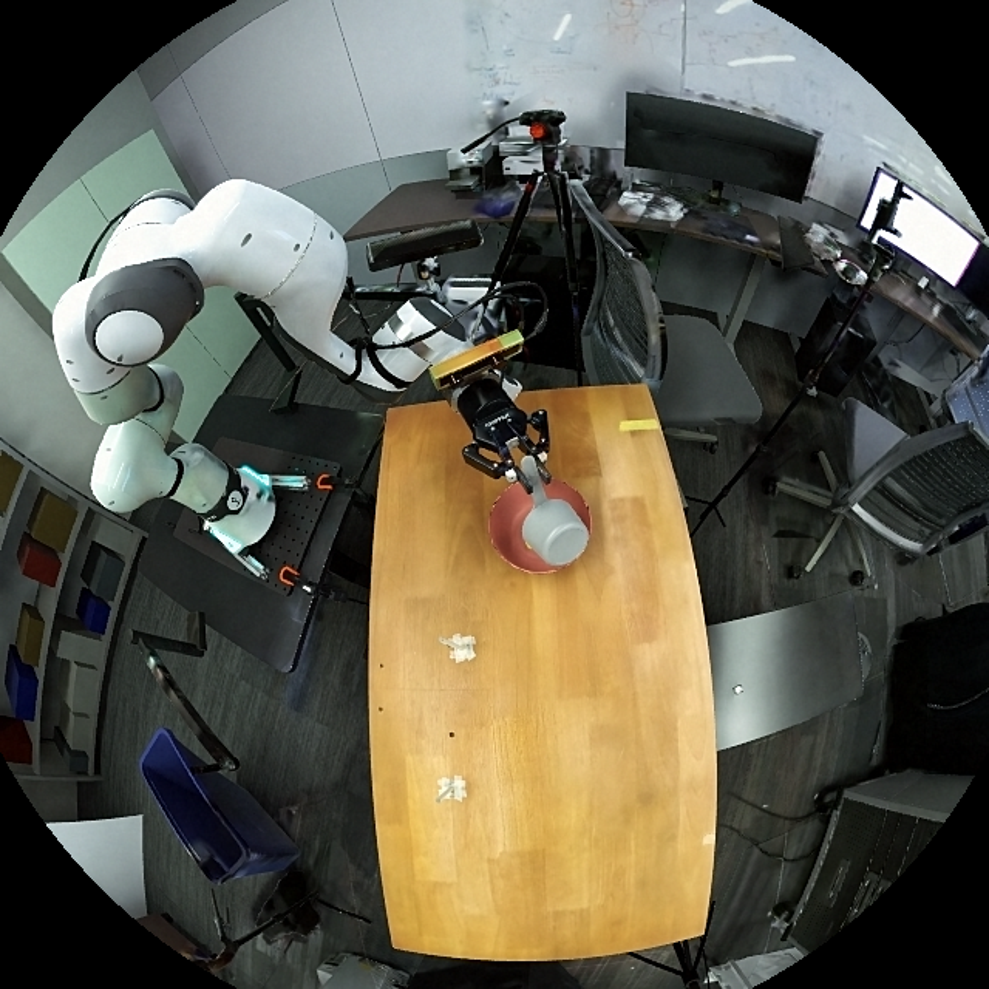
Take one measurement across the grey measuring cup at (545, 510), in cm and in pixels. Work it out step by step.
Actual size: about 7.0 cm
Opposite edges: (522, 529), (561, 499)
Size in pixels = sqrt((561 - 522)^2 + (529 - 499)^2) = 49 px
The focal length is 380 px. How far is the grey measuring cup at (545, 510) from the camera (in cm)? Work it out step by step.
Depth = focal length * actual size / size in pixels = 380 * 7.0 / 49 = 54.3 cm
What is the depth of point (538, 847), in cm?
44.2
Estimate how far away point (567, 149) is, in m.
1.31
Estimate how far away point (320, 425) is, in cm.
85.7
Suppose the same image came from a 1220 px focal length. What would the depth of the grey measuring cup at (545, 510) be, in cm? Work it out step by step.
Depth = focal length * actual size / size in pixels = 1220 * 7.0 / 49 = 174.3 cm
